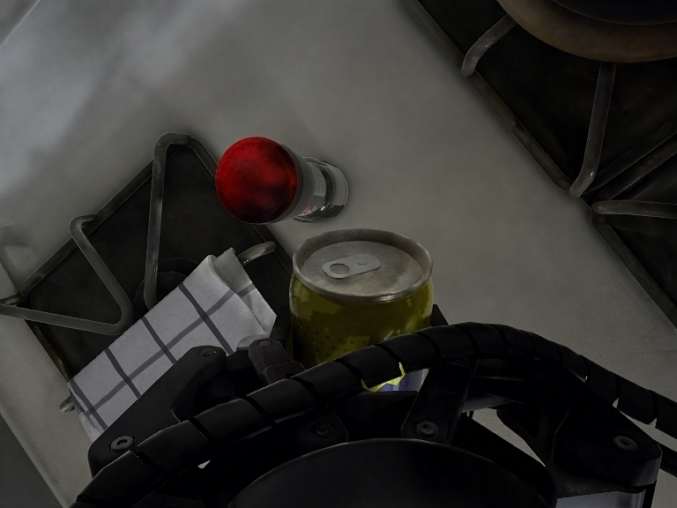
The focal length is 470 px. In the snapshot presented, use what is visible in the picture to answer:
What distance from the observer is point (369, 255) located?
0.188m

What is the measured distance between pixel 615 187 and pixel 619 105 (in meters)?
0.055

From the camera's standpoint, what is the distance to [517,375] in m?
0.157

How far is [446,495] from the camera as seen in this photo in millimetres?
70

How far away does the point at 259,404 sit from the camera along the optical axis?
0.114 m

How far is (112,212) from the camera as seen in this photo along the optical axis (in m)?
0.376

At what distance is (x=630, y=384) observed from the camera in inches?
6.33

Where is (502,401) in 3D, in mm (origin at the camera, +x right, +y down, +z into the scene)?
(51, 46, 147)

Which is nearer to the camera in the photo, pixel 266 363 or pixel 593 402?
pixel 593 402

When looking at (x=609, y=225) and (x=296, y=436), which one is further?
(x=609, y=225)

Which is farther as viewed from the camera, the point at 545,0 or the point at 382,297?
the point at 545,0

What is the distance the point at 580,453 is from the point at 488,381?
35 millimetres

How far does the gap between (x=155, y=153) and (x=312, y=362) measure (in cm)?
21.4

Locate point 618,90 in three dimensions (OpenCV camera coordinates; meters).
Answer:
(0.177, -0.104, 0.299)

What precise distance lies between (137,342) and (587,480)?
296 mm

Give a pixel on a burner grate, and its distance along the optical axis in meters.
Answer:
(649, 209), 0.257 meters

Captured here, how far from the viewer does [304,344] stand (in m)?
0.179

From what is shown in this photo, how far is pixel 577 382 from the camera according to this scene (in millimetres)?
141
